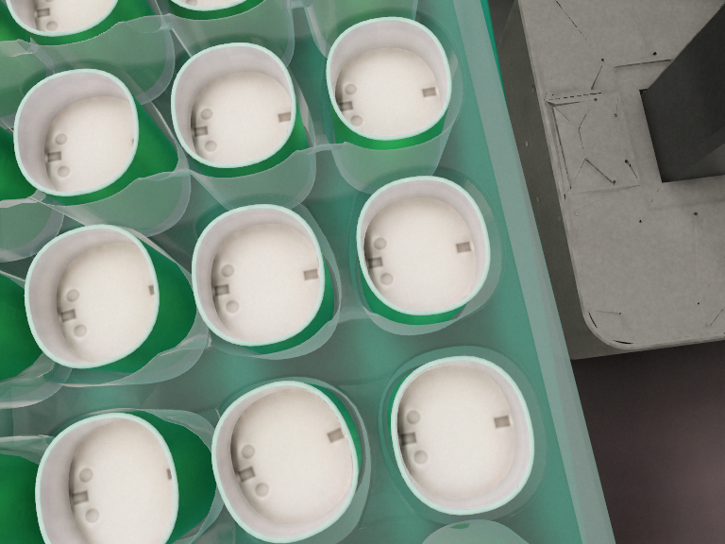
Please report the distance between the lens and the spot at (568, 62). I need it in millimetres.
737 mm
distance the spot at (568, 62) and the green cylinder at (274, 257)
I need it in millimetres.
708 mm
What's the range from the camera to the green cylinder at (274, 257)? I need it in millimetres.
137 mm
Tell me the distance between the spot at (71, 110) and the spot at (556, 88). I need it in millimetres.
688 mm
